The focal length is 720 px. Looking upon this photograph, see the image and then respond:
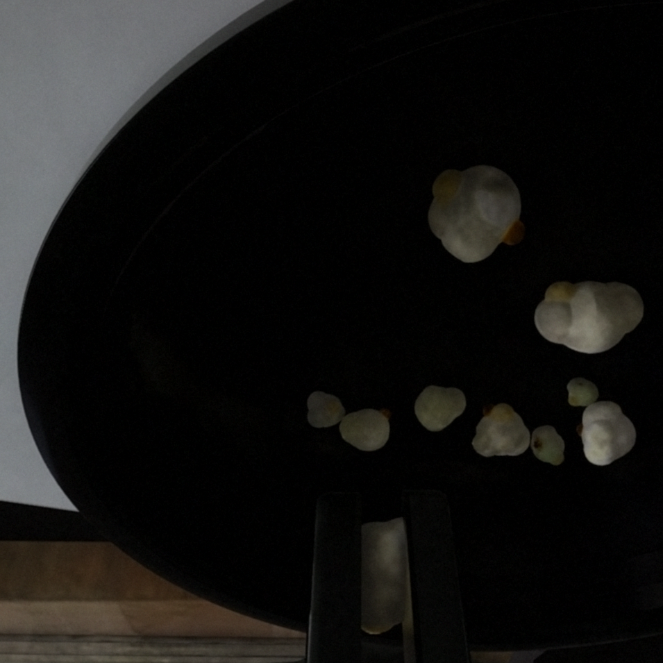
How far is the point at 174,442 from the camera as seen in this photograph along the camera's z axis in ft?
0.52

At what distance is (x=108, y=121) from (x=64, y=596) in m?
0.23

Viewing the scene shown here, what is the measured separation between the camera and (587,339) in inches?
6.06

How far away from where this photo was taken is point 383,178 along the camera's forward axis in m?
0.14

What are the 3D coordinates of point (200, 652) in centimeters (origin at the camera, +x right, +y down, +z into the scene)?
(-6.0, 14.7, 32.2)

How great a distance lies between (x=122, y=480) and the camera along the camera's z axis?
0.459 ft

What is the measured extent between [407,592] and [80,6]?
112 mm

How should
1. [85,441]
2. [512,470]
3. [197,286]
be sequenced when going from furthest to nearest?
[512,470], [197,286], [85,441]

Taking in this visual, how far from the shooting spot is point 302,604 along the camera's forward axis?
0.18m

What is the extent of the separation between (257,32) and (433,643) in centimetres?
7.7

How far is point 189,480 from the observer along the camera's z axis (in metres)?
0.16

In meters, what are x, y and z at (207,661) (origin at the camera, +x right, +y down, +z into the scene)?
(-0.056, 0.150, 0.319)

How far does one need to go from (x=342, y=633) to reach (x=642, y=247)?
0.11 metres

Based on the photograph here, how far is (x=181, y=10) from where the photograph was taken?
0.13 meters

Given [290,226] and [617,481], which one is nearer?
[290,226]

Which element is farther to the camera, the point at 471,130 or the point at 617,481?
the point at 617,481

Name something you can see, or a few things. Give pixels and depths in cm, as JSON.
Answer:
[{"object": "popcorn", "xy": [555, 446], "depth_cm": 19.5}]

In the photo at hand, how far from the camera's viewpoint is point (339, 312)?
172 millimetres
